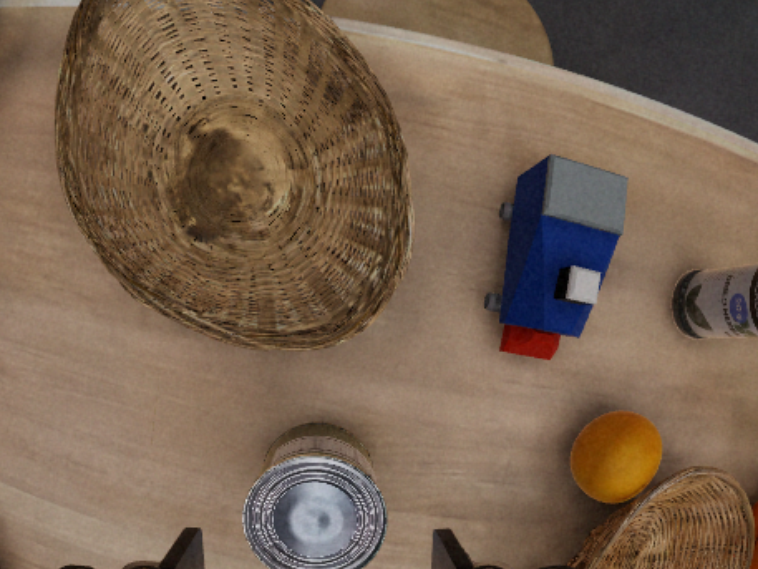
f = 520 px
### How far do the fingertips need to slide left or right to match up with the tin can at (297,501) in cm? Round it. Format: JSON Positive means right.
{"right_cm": -1}

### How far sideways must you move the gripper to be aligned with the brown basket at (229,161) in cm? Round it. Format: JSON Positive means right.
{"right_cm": -5}

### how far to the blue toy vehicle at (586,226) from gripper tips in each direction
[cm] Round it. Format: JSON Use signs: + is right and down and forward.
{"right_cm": 14, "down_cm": -13, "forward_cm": 5}

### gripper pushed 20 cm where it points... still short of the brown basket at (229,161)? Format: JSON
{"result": false}

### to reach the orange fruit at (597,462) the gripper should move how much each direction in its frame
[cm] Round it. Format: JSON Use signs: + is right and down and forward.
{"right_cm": 16, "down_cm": 0, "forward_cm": 6}

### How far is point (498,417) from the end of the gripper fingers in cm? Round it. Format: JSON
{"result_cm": 16}

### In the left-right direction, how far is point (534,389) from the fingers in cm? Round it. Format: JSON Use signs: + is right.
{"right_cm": 13}

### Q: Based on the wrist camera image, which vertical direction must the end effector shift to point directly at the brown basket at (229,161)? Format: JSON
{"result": "up"}

